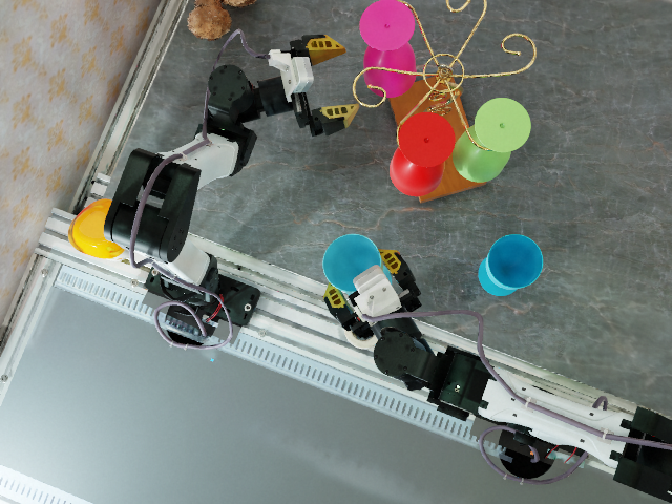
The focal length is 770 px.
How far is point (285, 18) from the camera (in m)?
1.437
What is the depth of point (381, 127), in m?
1.392
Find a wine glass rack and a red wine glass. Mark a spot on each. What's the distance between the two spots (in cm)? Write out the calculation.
Wine glass rack: at (445, 85), depth ≈ 110.1 cm
Red wine glass: at (411, 168), depth ≈ 110.5 cm
Offset in the image plane ≈ 12.7 cm
Depth offset = 110.5 - 110.1 = 0.4 cm
Straight-line distance = √(offset in the image plane² + depth offset²) = √(12.7² + 0.4²) = 12.7 cm
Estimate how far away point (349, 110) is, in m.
1.182
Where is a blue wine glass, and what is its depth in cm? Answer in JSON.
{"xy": [509, 270], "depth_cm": 127.5}
